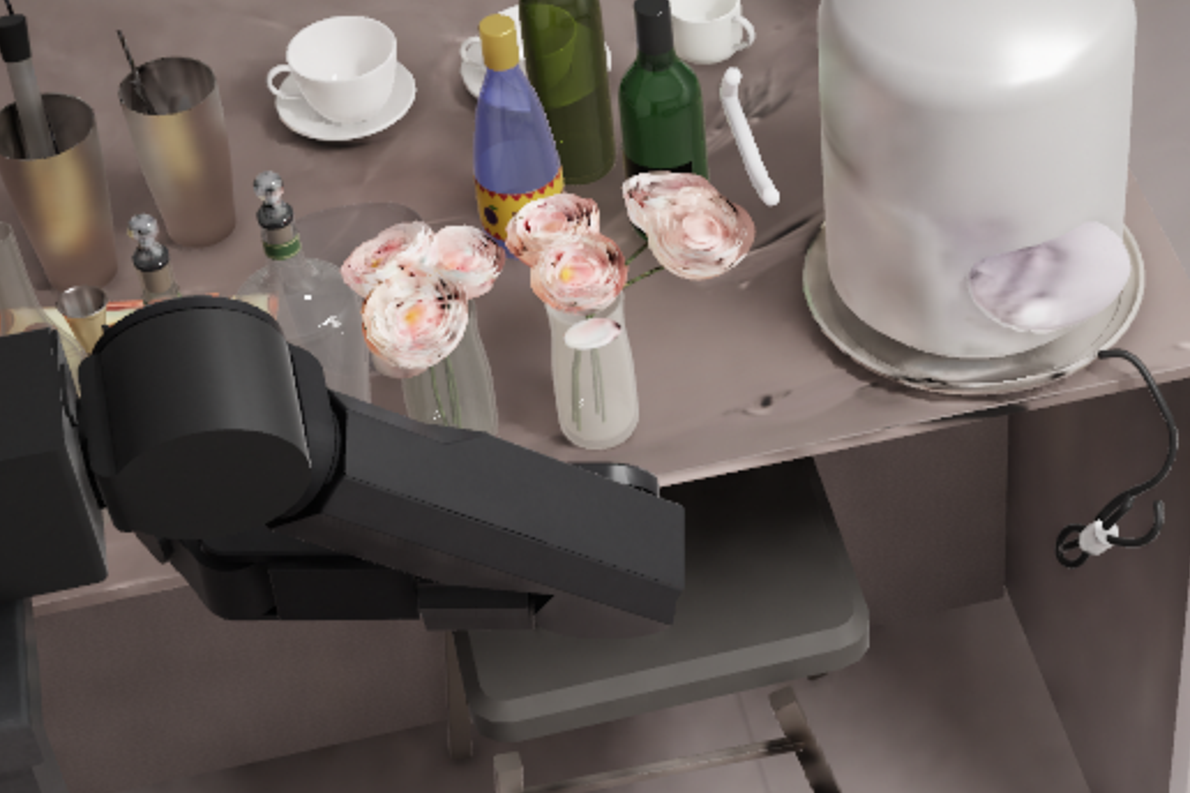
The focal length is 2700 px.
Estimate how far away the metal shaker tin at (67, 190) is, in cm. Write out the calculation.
True size ≈ 8.3 cm
Opposite edges: (11, 202), (107, 183)
Size in the image = √((107 - 11)² + (202 - 183)²) = 98 px
Distance = focal length × true size / size in the image = 2700 × 8.3 / 98 = 228.7 cm
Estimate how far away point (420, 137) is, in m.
2.58
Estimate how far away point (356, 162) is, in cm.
255.0
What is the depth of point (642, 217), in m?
2.17
